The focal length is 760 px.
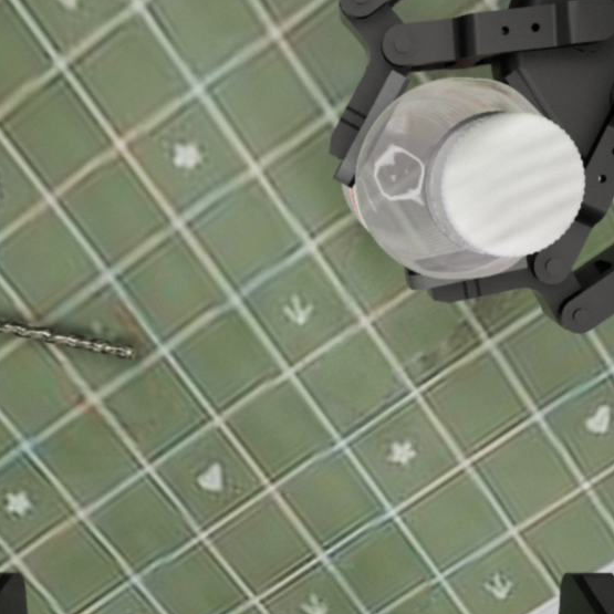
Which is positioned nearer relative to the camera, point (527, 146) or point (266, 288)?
point (527, 146)

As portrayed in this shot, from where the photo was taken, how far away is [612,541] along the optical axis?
1.409 ft

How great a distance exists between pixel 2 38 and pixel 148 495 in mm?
253

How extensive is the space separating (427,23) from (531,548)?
0.314 m

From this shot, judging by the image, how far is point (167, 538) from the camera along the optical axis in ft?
1.417

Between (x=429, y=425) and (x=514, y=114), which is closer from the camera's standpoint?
(x=514, y=114)

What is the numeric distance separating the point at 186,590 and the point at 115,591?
0.134 feet

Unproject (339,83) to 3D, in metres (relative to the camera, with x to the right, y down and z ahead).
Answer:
(0.016, -0.113, 0.385)

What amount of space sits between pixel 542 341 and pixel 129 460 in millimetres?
236

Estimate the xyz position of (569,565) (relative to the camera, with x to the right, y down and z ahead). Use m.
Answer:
(0.150, 0.148, 0.433)

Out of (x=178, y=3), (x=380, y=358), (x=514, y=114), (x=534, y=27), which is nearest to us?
(x=514, y=114)

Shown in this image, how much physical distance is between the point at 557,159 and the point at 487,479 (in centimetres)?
29.6

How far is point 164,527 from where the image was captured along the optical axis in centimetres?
43.1

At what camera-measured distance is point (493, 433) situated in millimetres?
418

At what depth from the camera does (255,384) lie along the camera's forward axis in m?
0.415

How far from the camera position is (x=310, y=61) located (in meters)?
0.383

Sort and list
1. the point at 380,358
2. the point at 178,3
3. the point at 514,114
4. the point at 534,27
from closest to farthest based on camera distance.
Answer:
the point at 514,114, the point at 534,27, the point at 178,3, the point at 380,358

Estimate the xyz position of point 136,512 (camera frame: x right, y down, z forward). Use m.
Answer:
(-0.096, 0.116, 0.429)

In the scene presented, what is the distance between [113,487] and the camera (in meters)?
0.427

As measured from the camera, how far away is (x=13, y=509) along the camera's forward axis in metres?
0.430

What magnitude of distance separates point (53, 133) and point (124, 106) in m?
0.039

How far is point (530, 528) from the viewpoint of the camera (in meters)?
0.428

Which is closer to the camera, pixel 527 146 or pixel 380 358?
pixel 527 146
